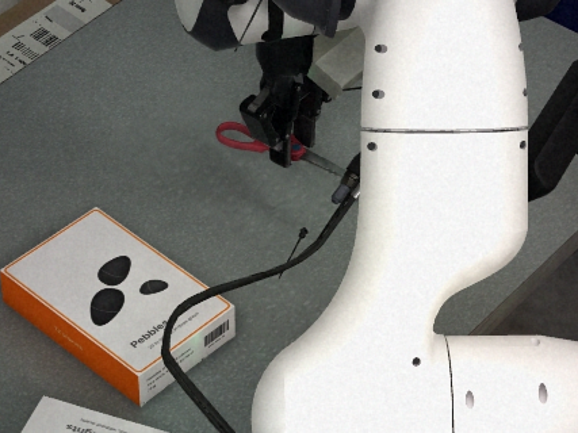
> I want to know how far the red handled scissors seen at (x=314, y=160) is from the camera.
6.8 feet.
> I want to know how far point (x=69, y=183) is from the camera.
7.0 feet.
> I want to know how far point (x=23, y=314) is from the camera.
6.5 feet.
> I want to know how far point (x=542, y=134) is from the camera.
5.1 feet.
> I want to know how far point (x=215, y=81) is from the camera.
7.4 feet.
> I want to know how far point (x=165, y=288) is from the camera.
6.4 feet.
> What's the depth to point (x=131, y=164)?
7.1 feet.
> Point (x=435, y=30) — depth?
4.3 feet.
